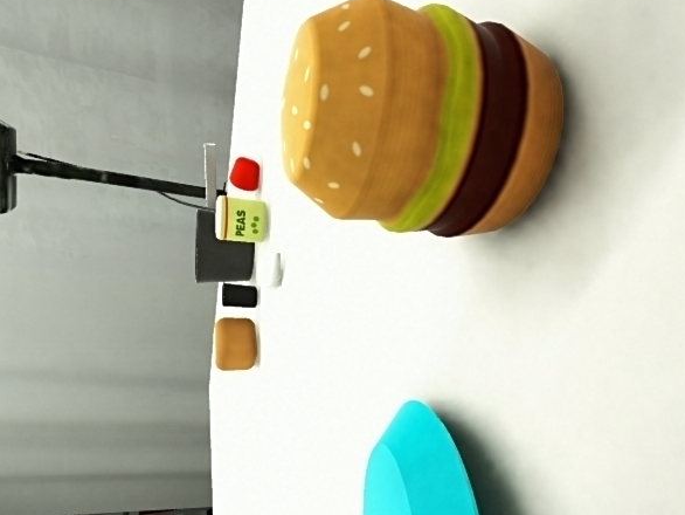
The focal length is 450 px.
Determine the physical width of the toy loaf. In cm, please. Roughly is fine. 5 centimetres
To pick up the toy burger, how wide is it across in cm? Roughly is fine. 6 centimetres
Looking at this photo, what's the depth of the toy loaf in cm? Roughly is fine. 51 centimetres
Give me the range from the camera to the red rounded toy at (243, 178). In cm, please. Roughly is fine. 52 centimetres
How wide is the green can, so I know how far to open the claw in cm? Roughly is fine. 5 centimetres
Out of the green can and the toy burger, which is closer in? the toy burger
